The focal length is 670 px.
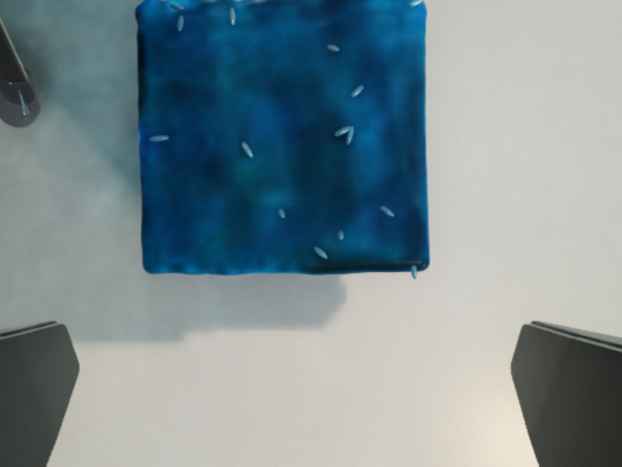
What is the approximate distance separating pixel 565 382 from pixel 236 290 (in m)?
0.12

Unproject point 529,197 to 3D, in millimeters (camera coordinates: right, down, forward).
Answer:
(64, -10, 195)

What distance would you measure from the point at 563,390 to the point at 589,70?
0.13 meters

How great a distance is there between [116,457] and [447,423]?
9.7cm

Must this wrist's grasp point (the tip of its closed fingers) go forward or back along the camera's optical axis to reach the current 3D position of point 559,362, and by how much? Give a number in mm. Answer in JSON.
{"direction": "back", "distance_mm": 19}

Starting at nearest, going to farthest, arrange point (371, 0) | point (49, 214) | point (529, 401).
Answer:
point (529, 401) < point (371, 0) < point (49, 214)

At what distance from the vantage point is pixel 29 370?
94 mm

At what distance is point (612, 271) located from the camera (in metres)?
0.20

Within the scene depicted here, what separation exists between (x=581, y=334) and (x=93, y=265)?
0.14 m

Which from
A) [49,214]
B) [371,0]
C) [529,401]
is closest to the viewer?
[529,401]

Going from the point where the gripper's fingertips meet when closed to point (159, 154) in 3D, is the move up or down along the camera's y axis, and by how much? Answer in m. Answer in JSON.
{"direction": "up", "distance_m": 0.034}

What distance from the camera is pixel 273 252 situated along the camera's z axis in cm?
13.4

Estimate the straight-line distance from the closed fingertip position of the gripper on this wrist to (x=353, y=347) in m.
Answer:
0.09

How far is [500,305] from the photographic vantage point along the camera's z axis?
0.639 ft

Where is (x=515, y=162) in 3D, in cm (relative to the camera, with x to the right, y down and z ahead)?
(5.9, -2.1, 19.5)

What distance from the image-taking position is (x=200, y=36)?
13.4 centimetres

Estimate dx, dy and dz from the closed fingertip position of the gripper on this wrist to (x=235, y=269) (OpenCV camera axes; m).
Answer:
(-0.012, -0.011, 0.024)

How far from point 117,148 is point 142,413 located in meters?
0.08

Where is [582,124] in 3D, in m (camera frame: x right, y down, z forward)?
(0.079, -0.032, 0.195)

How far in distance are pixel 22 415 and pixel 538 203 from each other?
15.1cm

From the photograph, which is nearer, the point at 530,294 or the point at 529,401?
the point at 529,401

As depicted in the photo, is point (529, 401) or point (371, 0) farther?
point (371, 0)

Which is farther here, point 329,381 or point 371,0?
point 329,381

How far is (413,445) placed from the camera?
7.67 inches

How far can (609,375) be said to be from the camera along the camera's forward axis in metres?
0.08

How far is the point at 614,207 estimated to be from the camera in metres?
0.20

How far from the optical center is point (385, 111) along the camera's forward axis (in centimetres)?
13.4
